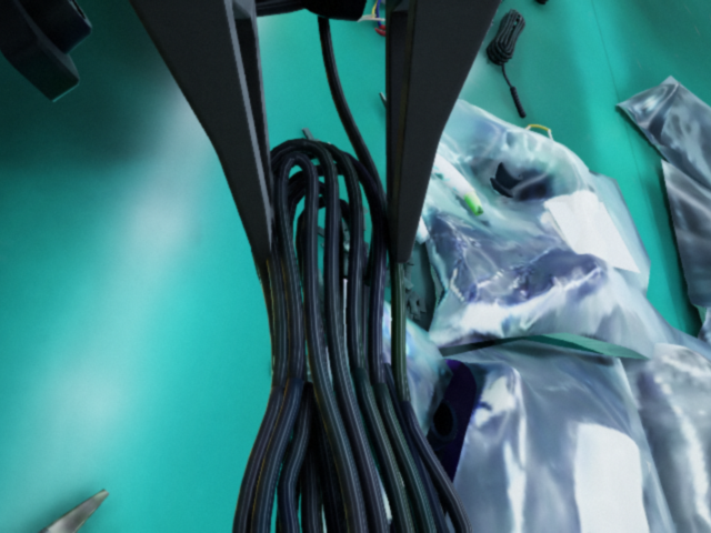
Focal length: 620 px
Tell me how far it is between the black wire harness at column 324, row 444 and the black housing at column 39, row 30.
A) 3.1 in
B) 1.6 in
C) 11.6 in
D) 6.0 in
D

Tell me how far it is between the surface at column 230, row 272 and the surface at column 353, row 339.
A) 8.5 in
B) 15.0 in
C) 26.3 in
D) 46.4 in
A

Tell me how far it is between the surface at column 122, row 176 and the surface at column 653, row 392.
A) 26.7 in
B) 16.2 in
B

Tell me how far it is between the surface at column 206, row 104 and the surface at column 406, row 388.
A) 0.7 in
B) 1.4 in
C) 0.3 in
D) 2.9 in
D

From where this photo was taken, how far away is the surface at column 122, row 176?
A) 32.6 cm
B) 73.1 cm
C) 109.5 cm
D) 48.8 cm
A

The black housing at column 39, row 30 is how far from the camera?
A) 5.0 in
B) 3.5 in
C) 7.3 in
C

